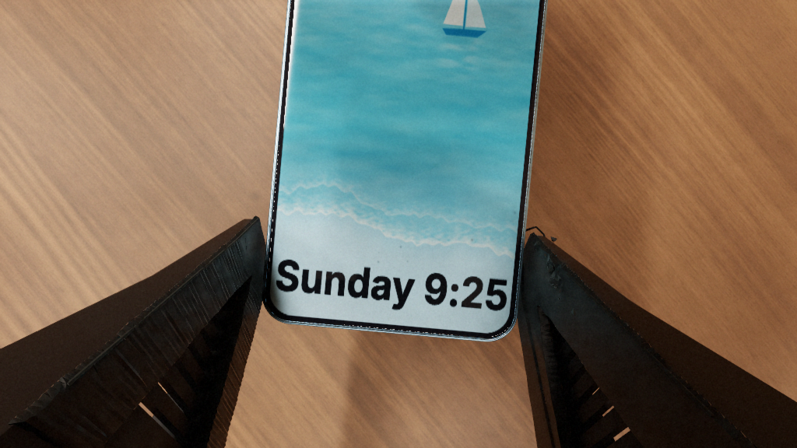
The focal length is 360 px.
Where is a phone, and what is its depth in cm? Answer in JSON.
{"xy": [411, 171], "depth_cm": 9.9}
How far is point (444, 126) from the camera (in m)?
0.099
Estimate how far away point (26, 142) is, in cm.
17.2
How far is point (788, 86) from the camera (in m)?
0.179
